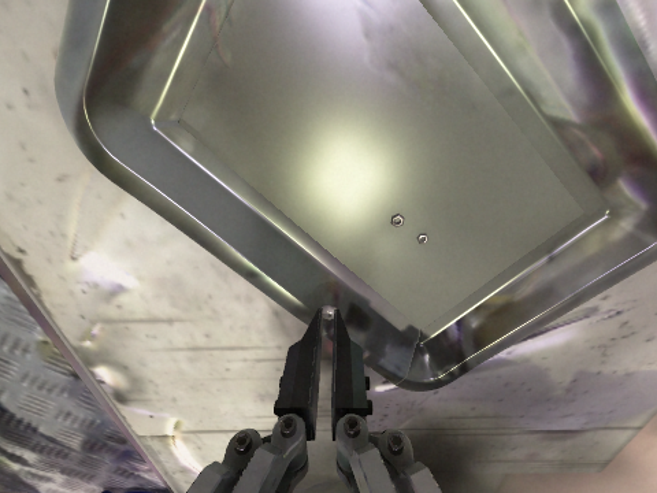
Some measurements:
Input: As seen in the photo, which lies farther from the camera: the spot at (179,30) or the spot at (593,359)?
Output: The spot at (593,359)
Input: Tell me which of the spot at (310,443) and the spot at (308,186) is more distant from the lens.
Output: The spot at (310,443)
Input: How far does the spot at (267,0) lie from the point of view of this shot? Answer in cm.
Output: Around 12.5 cm
